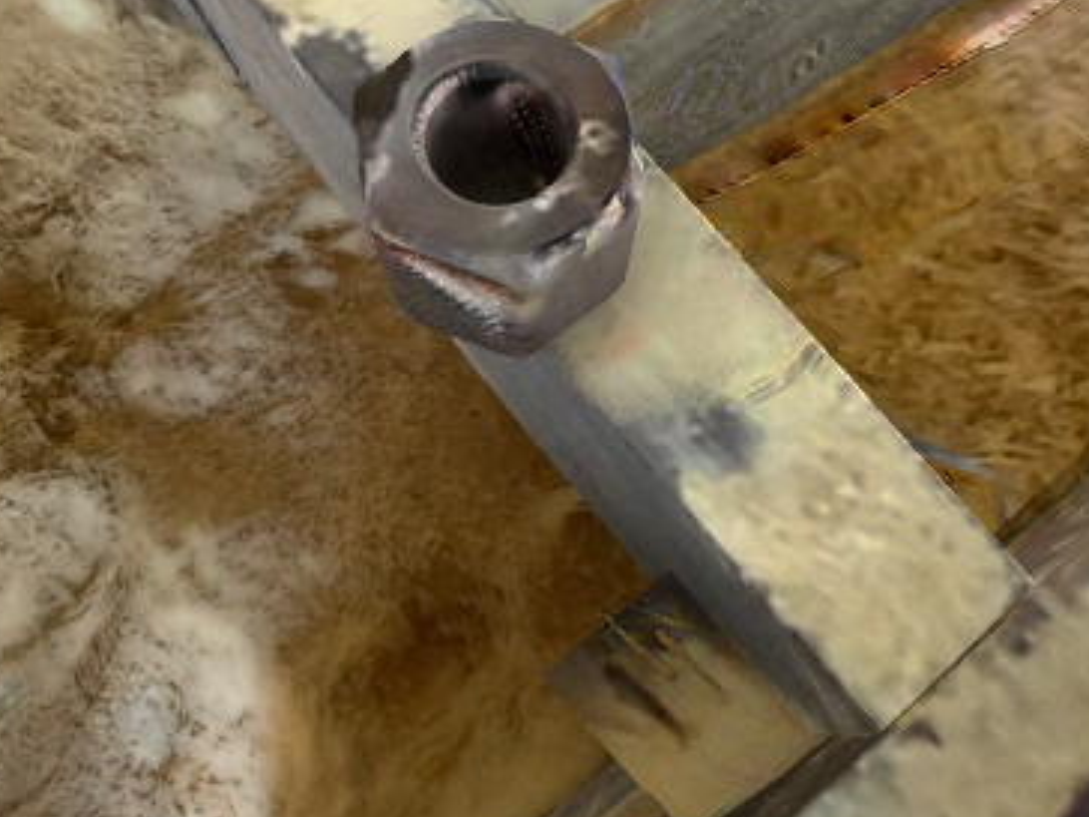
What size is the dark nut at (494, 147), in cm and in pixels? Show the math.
Real size: about 5.3 cm
Edges: (466, 15), (537, 352)
Size in pixels = sqrt((537 - 466)^2 + (352 - 15)^2) = 344 px
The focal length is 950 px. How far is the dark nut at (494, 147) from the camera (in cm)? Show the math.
Distance = focal length * real size / size in pixels = 950 * 5.3 / 344 = 14.6 cm
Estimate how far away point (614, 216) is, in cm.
14.0
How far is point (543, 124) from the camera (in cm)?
15.4
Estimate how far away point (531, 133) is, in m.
0.158
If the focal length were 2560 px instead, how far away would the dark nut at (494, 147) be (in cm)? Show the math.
Distance = focal length * real size / size in pixels = 2560 * 5.3 / 344 = 39.4 cm
